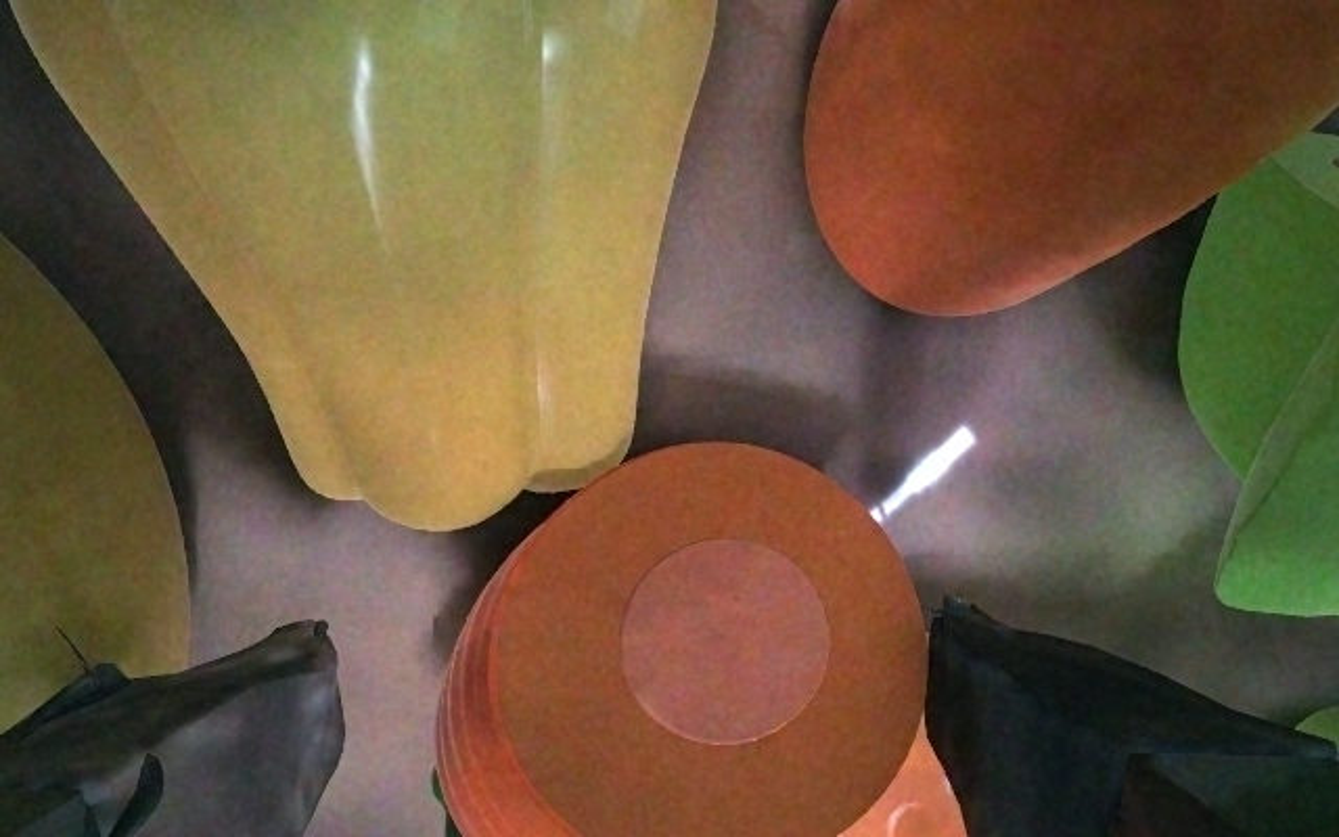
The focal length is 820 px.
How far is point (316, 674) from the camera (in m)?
0.07
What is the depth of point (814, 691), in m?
0.07
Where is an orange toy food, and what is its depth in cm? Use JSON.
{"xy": [764, 628], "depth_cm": 6.9}
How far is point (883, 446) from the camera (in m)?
0.09
